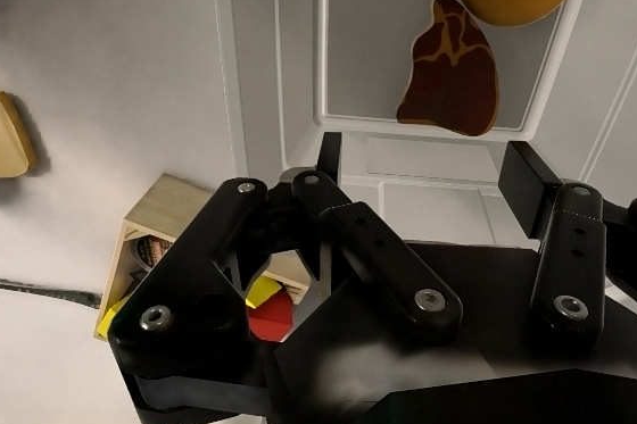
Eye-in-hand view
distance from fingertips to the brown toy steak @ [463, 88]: 11 cm
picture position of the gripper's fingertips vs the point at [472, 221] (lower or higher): higher
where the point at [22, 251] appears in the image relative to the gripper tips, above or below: below
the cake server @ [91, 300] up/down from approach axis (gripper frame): 22 cm down
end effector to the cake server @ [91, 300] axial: 12 cm
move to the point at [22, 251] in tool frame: 33 cm left, 16 cm down and 12 cm forward
